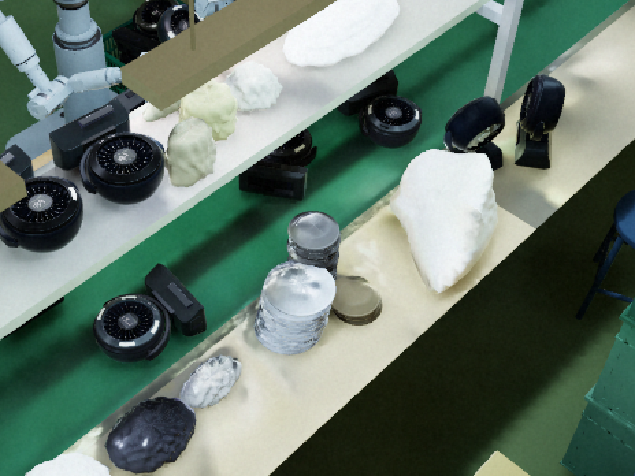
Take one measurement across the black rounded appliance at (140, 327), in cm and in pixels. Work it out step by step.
Actual size ≈ 27.0 cm
Endpoints: (105, 354), (189, 291)
Size in the image = √((189 - 105)² + (354 - 291)²) = 105 px
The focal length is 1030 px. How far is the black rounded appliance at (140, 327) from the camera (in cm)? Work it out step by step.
Depth = focal length · actual size / size in the image = 1030 · 27.0 / 105 = 264.9 cm
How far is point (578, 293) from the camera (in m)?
3.86
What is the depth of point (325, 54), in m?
2.82
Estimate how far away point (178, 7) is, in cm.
392.6
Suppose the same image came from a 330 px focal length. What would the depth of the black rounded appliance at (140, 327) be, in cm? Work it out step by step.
Depth = focal length · actual size / size in the image = 330 · 27.0 / 105 = 84.9 cm
